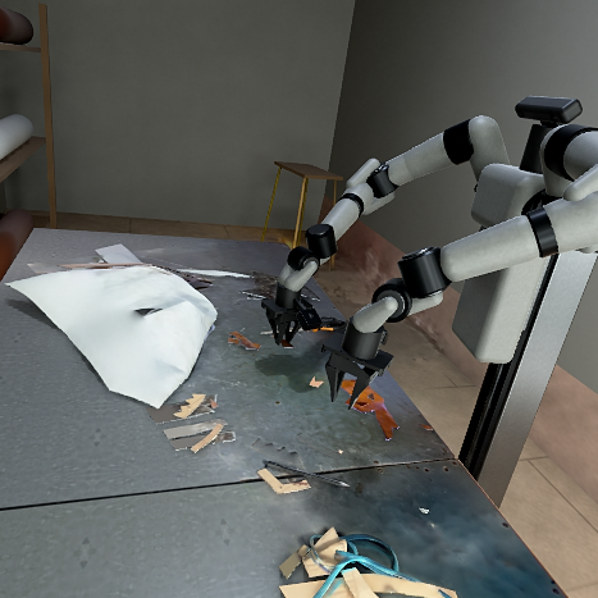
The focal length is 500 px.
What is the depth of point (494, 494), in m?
1.341
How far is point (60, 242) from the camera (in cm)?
164.6
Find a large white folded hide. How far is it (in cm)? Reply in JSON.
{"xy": [109, 314], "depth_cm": 112.5}
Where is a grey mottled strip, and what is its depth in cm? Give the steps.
Position in the image: (178, 434)
Endpoints: (165, 435), (226, 422)
Size in the image = √((226 − 165)² + (435 − 422)²) = 62 px
Actual size ≈ 11.0 cm
Depth = focal length × actual size ÷ size in the image = 500 × 11.0 ÷ 62 = 88.7 cm
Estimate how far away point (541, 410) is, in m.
2.500
